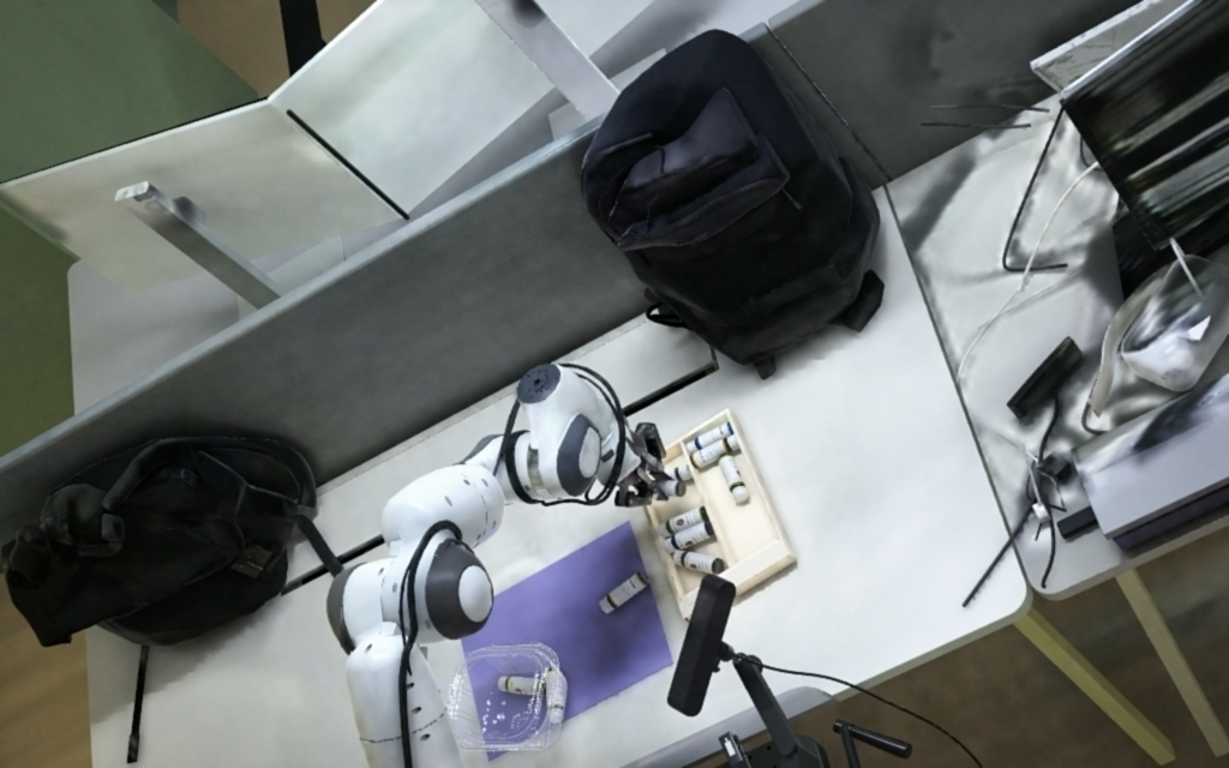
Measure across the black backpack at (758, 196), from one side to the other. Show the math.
Physical size ≈ 36.5 cm
Edges: (645, 288), (829, 139)
Apparent size = √((829 − 645)² + (288 − 139)²) = 237 px
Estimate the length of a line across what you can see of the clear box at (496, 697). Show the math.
Physical size ≈ 17.8 cm
Edges: (447, 700), (566, 694)
Apparent size = √((566 − 447)² + (700 − 694)²) = 119 px
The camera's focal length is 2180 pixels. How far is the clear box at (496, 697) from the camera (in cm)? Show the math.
Distance from the camera = focal length × physical size / apparent size = 2180 × 17.8 / 119 = 326.1 cm
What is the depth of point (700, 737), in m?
3.062
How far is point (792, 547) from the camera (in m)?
3.123
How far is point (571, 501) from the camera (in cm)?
306.9
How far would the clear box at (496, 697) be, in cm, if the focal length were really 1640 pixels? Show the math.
Distance from the camera = focal length × physical size / apparent size = 1640 × 17.8 / 119 = 245.3 cm
